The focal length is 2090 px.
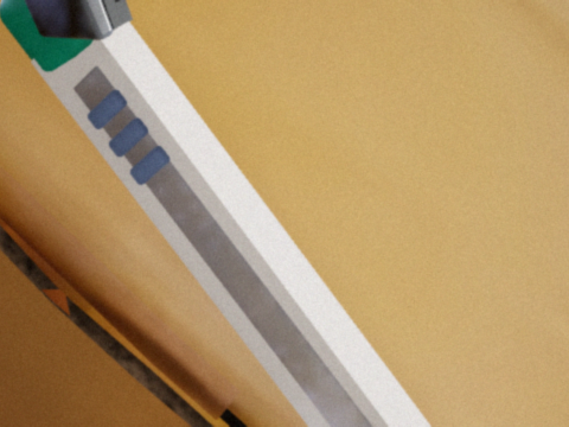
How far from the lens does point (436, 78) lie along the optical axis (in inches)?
18.04

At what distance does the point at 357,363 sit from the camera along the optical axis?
0.410 m

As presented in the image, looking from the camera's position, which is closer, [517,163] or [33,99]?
[33,99]

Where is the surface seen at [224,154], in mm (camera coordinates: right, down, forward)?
(-12, -12, 415)

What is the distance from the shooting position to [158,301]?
0.420m

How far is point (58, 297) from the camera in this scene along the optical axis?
1.375 feet

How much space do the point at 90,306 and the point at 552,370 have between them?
4.01 inches

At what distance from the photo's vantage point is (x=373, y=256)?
1.443 feet

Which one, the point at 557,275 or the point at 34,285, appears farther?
the point at 557,275

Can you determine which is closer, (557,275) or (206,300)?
(206,300)

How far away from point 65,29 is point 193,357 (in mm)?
83

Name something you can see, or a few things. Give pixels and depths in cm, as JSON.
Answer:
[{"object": "utility knife", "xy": [166, 123], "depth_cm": 40.9}]

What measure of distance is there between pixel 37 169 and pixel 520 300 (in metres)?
0.108

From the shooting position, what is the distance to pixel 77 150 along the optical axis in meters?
0.424

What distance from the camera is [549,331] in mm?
449

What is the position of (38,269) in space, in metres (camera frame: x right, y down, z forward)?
(-0.049, 0.011, 0.419)

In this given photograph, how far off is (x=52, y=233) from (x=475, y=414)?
9.7 centimetres

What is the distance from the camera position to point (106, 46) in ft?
1.343
